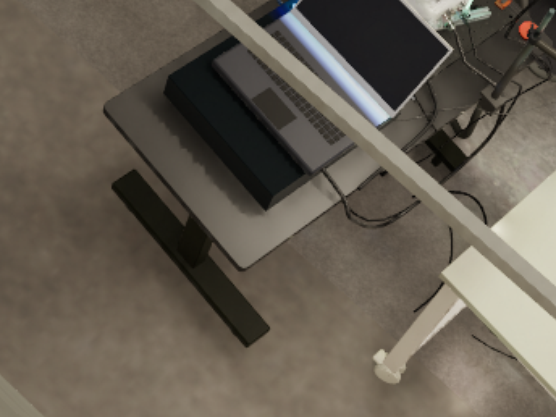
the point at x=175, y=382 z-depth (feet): 14.6
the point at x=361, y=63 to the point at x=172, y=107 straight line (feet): 1.7
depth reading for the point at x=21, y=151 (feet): 15.3
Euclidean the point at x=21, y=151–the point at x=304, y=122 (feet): 3.7
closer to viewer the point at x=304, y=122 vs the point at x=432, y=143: point at x=304, y=122
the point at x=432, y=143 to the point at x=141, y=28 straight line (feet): 3.3
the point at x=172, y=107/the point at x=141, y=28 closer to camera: point at x=172, y=107
